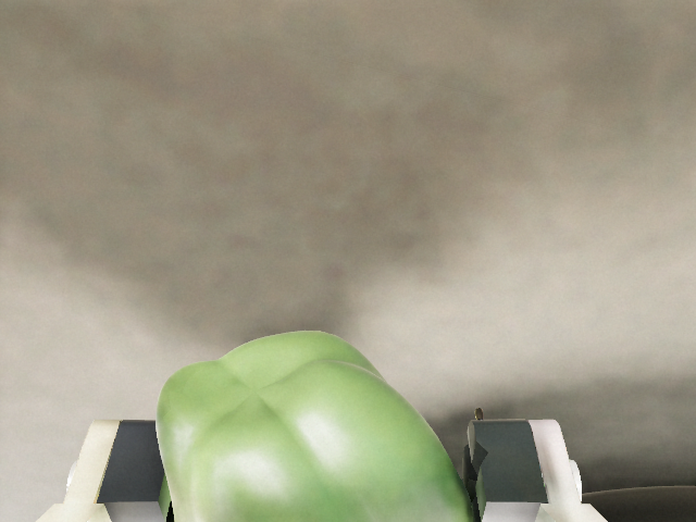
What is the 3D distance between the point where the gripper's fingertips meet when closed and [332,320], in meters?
0.031

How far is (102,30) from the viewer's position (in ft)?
0.358

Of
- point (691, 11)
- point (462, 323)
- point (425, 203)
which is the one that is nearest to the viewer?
point (691, 11)

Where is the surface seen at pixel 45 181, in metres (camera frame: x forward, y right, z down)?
(0.127, -0.055, -0.014)

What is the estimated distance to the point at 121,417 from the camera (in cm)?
17.2

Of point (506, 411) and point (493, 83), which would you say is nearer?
point (493, 83)

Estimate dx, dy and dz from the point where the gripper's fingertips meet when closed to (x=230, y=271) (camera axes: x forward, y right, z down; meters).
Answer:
(0.015, -0.020, -0.030)

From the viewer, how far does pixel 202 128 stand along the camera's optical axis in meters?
0.120

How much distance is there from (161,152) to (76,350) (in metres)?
0.058

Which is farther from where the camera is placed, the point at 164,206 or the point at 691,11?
the point at 164,206

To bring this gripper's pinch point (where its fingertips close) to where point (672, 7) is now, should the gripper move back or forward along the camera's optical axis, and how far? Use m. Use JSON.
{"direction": "back", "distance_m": 0.019}

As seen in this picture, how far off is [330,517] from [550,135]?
7.3 centimetres

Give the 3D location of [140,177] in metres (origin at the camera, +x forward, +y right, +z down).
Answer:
(0.127, -0.037, -0.015)

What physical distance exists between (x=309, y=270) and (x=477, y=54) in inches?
2.11

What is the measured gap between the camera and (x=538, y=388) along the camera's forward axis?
166mm

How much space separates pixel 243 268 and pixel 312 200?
0.022 metres

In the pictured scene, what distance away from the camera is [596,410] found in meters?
0.171

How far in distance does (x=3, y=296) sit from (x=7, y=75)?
0.169 feet

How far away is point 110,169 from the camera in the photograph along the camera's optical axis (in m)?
0.126

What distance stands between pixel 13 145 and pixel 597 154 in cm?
10.2

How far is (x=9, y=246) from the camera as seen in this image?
0.137 metres

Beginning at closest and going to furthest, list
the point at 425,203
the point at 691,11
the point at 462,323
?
the point at 691,11 → the point at 425,203 → the point at 462,323

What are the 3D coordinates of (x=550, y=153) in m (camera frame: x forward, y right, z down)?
(0.124, 0.036, -0.019)

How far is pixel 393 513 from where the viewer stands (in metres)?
0.100

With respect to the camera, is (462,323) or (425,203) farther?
(462,323)

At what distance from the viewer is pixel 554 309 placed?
0.488 ft

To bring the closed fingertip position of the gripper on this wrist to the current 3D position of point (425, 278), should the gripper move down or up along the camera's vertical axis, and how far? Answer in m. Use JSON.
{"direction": "up", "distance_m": 0.028}
